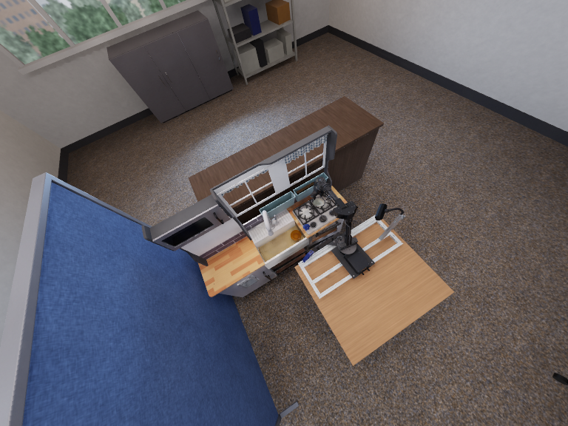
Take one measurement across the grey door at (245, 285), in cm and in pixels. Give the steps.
Actual size ≈ 33.5 cm
Opposite edges: (230, 295), (270, 270)
Apparent size = √((270 − 230)² + (295 − 270)²) = 47 px
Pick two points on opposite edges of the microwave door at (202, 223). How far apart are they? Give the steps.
Actual size ≈ 32.6 cm
Opposite edges: (162, 245), (224, 211)
Apparent size = √((224 − 162)² + (245 − 211)²) = 71 px
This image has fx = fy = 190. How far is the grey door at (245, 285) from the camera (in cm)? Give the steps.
Depth = focal length × actual size ÷ apparent size = 190 × 33.5 ÷ 47 = 135.4 cm
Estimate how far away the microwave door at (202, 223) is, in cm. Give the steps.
Depth = focal length × actual size ÷ apparent size = 190 × 32.6 ÷ 71 = 87.2 cm
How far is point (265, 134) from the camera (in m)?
2.557
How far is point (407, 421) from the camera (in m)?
1.160
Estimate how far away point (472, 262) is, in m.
1.504
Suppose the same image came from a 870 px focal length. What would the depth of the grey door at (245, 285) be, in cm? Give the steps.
Depth = focal length × actual size ÷ apparent size = 870 × 33.5 ÷ 47 = 620.1 cm
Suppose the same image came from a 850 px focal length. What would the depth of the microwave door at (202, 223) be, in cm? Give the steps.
Depth = focal length × actual size ÷ apparent size = 850 × 32.6 ÷ 71 = 390.3 cm
